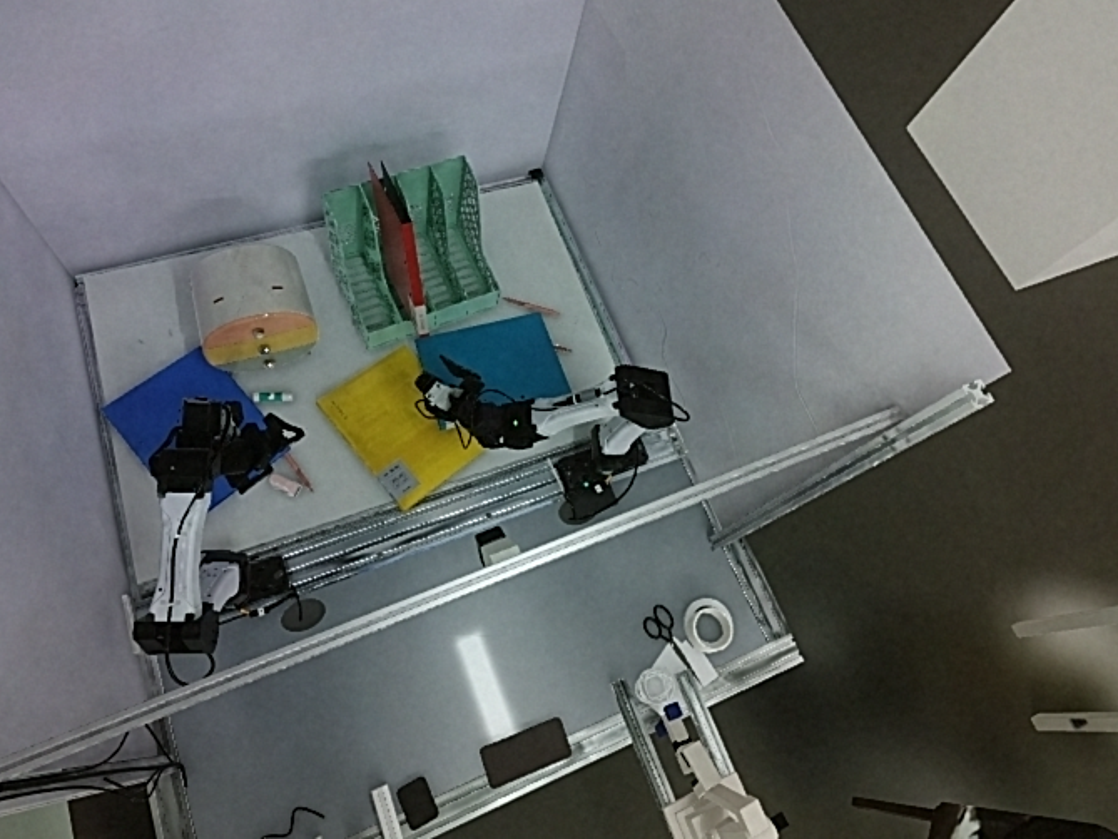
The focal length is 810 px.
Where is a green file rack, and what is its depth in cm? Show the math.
Position in the image: (416, 188)
Endpoints: (430, 163), (468, 317)
Size in the image = sqrt((468 - 430)^2 + (317 - 163)^2) = 159 px
Real size ≈ 36.4 cm
Distance = focal length * real size / size in the image = 810 * 36.4 / 159 = 185.4 cm
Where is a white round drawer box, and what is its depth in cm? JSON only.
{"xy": [268, 300], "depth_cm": 158.3}
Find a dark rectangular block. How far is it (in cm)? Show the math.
Position in the image: (497, 759)
Endpoints: (484, 769), (566, 736)
Size in the image = sqrt((566 - 484)^2 + (769 - 736)^2) = 88 px
Real size ≈ 16.6 cm
Distance = focal length * real size / size in the image = 810 * 16.6 / 88 = 152.8 cm
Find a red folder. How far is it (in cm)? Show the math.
Position in the image: (393, 228)
Endpoints: (385, 167), (413, 325)
Size in the image = sqrt((413 - 385)^2 + (325 - 167)^2) = 160 px
Real size ≈ 34.5 cm
Distance = focal length * real size / size in the image = 810 * 34.5 / 160 = 174.7 cm
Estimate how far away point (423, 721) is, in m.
1.544
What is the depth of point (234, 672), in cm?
86.2
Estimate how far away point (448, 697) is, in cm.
156.8
